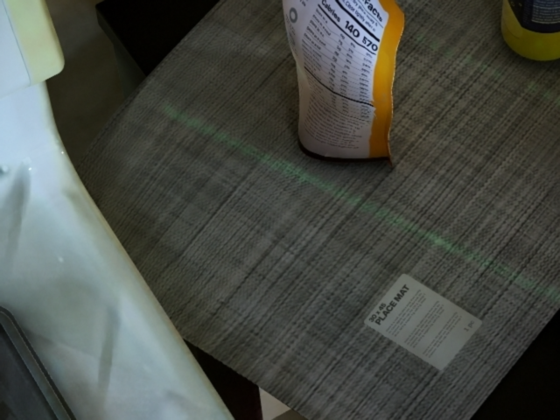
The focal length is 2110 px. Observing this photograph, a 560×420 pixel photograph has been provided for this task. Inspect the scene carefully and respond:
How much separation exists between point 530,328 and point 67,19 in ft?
1.372

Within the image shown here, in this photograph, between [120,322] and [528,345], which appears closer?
[120,322]

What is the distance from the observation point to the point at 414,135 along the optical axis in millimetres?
1433

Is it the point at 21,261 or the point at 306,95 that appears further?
the point at 306,95

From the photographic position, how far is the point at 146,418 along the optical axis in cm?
114.0

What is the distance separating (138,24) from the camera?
4.904 feet

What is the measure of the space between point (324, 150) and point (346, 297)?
0.347 ft

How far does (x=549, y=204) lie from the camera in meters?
1.399

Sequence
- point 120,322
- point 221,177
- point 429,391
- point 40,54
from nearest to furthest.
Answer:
1. point 40,54
2. point 120,322
3. point 429,391
4. point 221,177

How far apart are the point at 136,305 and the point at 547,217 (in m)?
0.342

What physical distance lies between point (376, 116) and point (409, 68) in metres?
0.120

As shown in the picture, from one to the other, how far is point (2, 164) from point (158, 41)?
11.95 inches

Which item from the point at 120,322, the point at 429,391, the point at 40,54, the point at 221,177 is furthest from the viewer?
the point at 221,177

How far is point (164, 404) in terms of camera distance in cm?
113.9

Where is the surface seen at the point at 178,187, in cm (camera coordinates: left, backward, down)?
(6.9, -142.1, -1.5)

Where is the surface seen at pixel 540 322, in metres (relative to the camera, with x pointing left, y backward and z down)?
(-0.166, -1.352, 0.072)

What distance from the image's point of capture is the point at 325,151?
1411mm

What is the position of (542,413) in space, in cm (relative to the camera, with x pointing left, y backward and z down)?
(-16.3, -131.9, 12.7)

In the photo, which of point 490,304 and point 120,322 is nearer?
point 120,322

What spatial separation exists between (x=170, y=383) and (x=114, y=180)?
0.317m

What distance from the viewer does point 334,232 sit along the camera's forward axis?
1.394 metres

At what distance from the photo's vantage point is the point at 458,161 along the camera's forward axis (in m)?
1.420

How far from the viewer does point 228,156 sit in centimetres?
143.0
